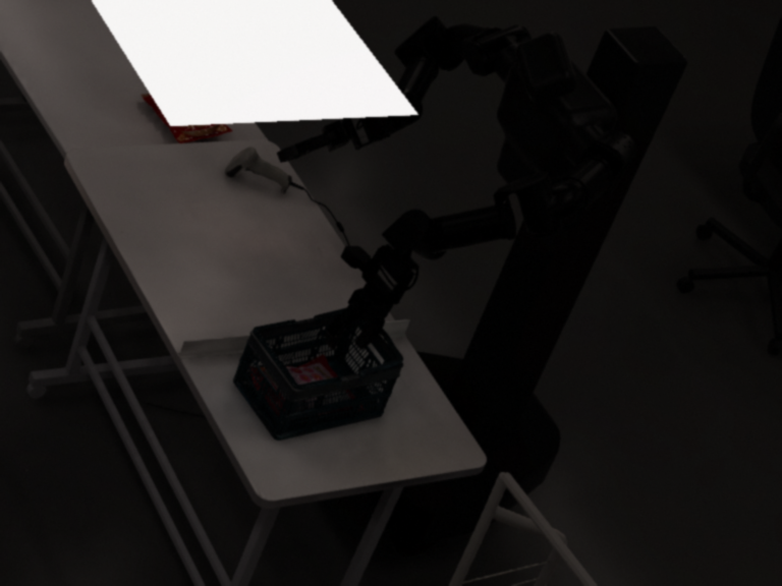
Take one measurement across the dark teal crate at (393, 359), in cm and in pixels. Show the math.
Real size: about 36.9 cm
Opposite edges: (239, 390), (399, 352)
Size in pixels = sqrt((399 - 239)^2 + (390 - 352)^2) = 164 px
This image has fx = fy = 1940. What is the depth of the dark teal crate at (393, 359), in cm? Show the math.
Depth = focal length * real size / size in pixels = 1940 * 36.9 / 164 = 436.5 cm
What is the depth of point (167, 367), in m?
5.375
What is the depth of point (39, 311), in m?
5.488
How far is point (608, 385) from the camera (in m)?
6.055
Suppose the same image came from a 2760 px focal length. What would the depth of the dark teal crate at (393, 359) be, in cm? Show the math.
Depth = focal length * real size / size in pixels = 2760 * 36.9 / 164 = 621.0 cm
